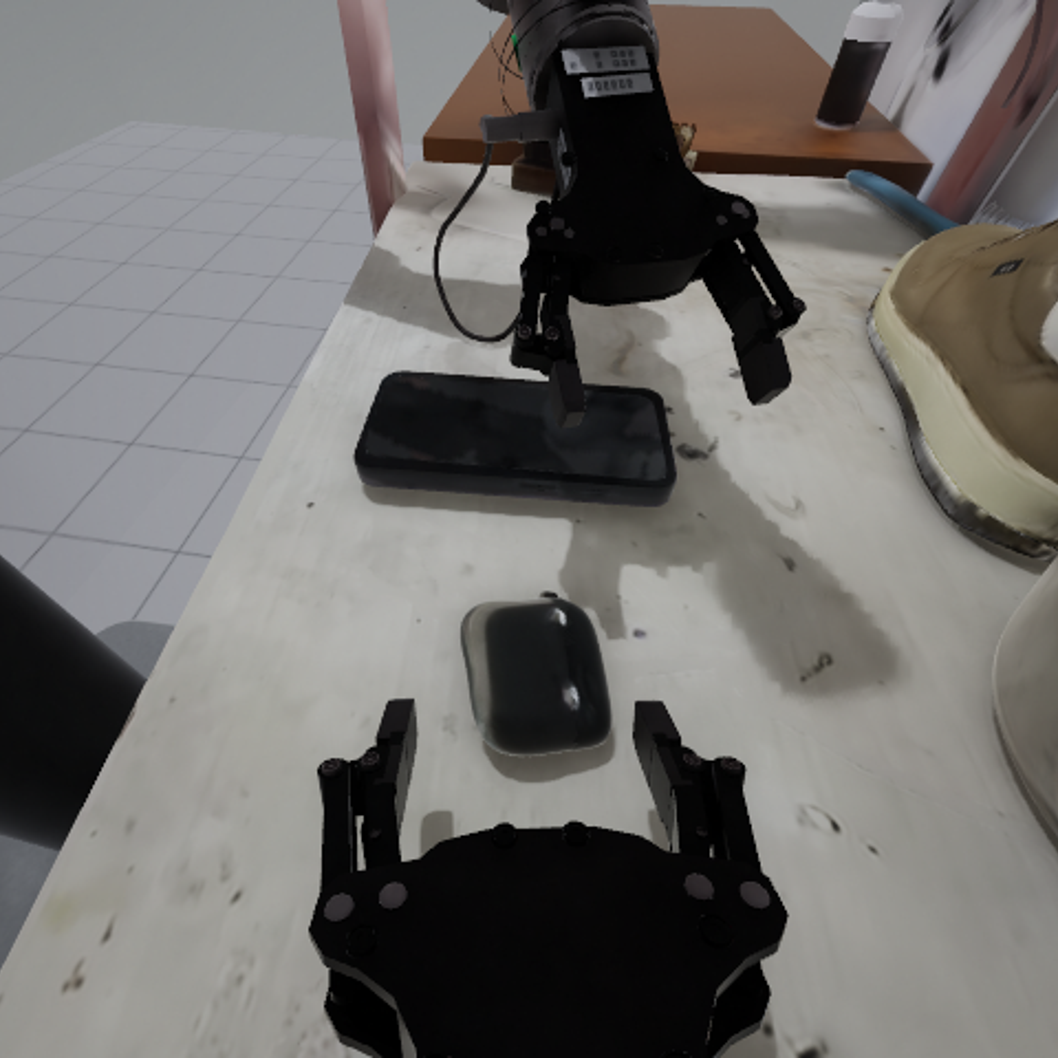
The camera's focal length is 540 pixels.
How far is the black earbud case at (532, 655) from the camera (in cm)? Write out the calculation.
Actual size ≈ 5.8 cm
Edge pixels: (523, 599), (549, 753)
Size in the image = √((549 − 523)² + (753 − 599)²) = 156 px
Distance from the camera = focal length × actual size / size in the image = 540 × 5.8 / 156 = 20.1 cm
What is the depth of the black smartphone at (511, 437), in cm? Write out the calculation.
Actual size ≈ 16.1 cm
Edge pixels: (364, 427), (671, 449)
Size in the image = √((671 − 364)² + (449 − 427)²) = 308 px
Distance from the camera = focal length × actual size / size in the image = 540 × 16.1 / 308 = 28.2 cm
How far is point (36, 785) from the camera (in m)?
0.34
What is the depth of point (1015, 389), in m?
0.25
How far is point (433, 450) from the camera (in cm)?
27.8
